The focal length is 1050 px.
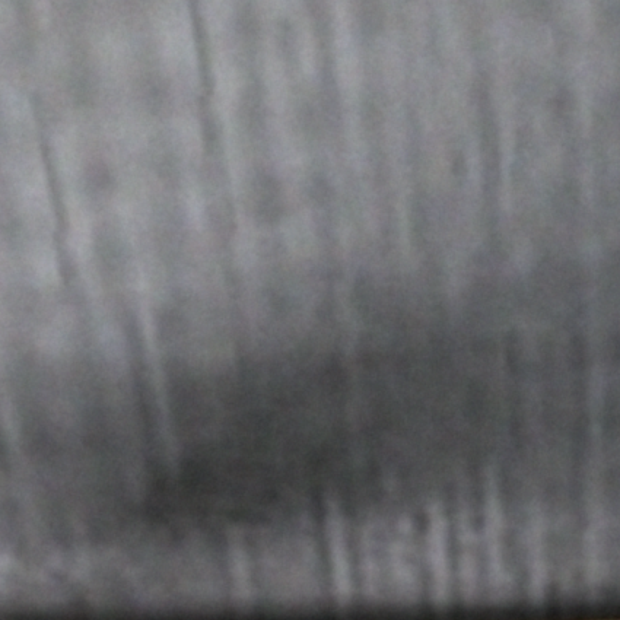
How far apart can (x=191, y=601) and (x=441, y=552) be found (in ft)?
0.140

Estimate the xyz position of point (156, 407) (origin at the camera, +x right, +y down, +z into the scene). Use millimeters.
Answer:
(-24, 15, 163)

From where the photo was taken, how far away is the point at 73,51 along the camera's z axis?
0.477 ft

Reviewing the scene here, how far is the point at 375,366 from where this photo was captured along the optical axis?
0.162 meters

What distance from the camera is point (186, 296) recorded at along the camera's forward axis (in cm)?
15.8

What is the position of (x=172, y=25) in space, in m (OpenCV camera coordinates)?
(-0.019, -0.039, 0.145)

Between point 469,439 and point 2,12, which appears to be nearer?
point 2,12

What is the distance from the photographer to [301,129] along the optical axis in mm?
150

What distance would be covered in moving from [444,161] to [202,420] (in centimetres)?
5.4

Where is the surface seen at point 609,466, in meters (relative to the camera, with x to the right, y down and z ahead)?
(0.048, 0.025, 0.169)

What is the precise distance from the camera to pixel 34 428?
0.538ft

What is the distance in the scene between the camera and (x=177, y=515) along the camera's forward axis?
0.170 meters

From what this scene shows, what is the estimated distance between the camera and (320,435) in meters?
0.166

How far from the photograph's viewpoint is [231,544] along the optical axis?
172mm

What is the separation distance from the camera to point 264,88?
14.8 centimetres

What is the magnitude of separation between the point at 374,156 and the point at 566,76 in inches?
1.14

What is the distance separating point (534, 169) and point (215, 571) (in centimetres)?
8.2

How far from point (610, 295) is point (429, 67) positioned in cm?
4.4

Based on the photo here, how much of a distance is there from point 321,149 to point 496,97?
1.01 inches
